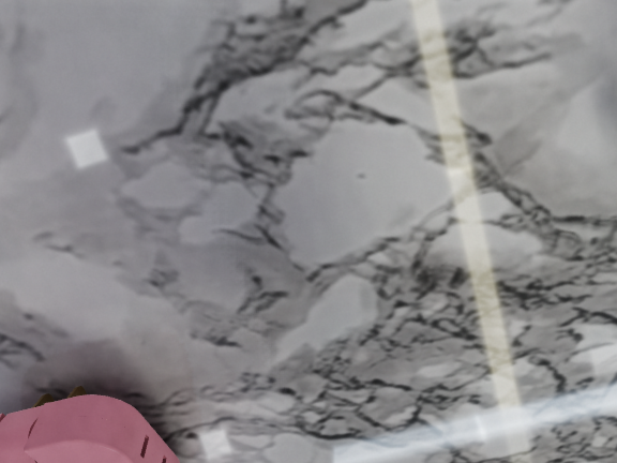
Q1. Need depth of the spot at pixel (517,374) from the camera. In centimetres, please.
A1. approximately 16.7 centimetres

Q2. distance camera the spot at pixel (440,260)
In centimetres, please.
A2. approximately 15.9 centimetres

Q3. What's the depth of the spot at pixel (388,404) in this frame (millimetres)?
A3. approximately 174 millimetres

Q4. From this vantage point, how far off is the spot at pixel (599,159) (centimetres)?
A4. approximately 14.7 centimetres

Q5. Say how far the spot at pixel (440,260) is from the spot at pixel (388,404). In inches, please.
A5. approximately 2.2 inches

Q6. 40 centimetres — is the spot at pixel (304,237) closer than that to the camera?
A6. yes

